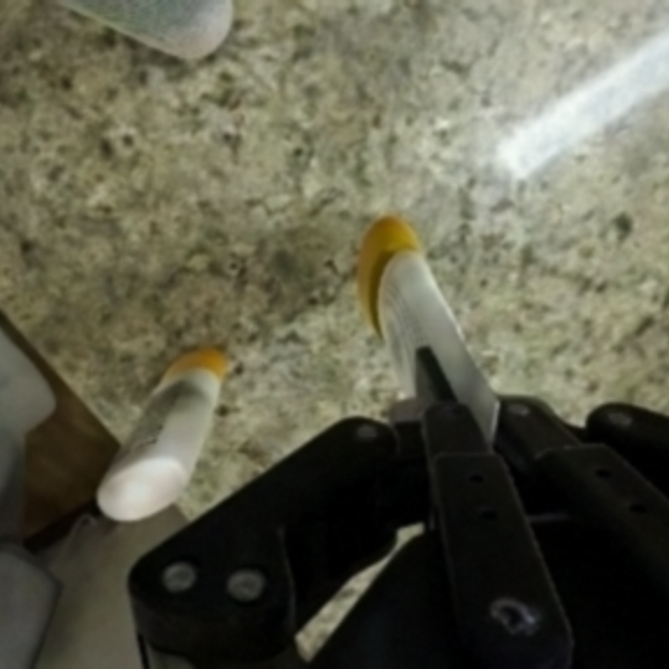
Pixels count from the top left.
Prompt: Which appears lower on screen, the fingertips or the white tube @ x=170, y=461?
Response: The white tube @ x=170, y=461 is lower in the photo.

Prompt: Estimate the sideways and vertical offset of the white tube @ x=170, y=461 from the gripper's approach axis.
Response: You'd move 8.9 cm left and 5.5 cm down.

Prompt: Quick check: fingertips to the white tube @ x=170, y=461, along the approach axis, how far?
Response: The white tube @ x=170, y=461: 4.6 cm.

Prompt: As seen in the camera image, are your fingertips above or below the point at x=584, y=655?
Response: In the camera image, the fingertips are above the point at x=584, y=655.

